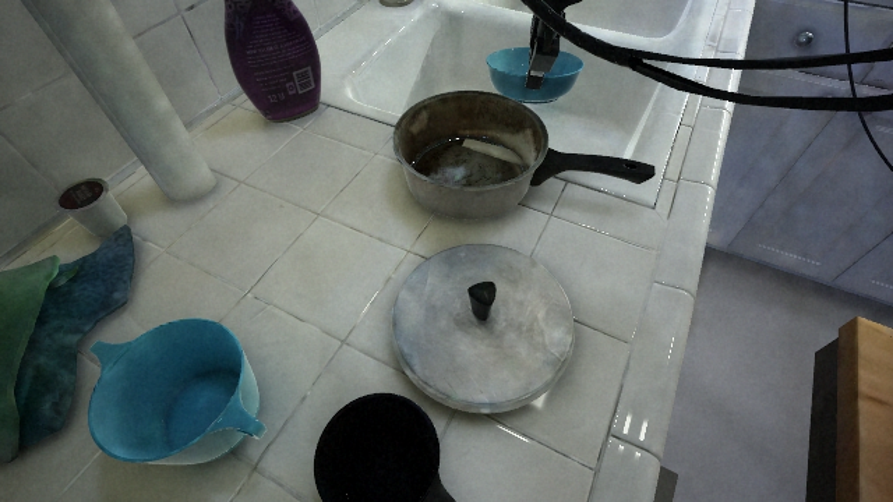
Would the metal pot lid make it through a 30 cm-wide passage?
Yes
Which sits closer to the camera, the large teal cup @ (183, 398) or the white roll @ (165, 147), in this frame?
large teal cup
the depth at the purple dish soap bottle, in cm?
48.1
